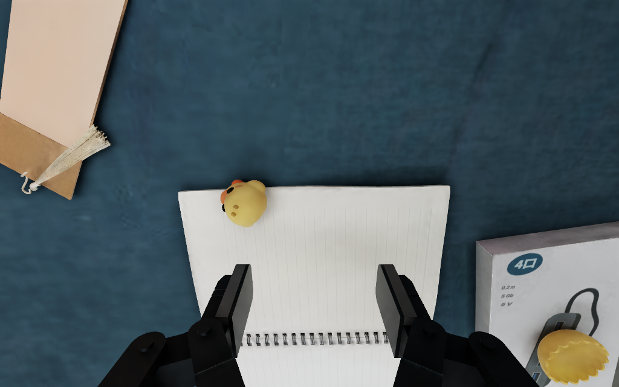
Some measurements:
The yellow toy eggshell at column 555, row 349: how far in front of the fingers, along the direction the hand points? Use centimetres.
4.0
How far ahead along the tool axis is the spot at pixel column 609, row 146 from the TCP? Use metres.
0.084
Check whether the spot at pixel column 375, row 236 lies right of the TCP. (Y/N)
Y
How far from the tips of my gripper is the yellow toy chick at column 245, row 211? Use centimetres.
7.4
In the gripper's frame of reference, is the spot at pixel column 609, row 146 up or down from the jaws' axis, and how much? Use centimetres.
5.0 up
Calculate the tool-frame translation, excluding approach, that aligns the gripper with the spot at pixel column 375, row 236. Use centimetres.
4.9 to the right and 2.0 down
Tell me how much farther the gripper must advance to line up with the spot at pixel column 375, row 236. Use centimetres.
7.7
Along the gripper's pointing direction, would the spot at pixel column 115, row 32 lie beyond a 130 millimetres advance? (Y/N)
N
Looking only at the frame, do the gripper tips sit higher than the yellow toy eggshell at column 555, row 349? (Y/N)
Y
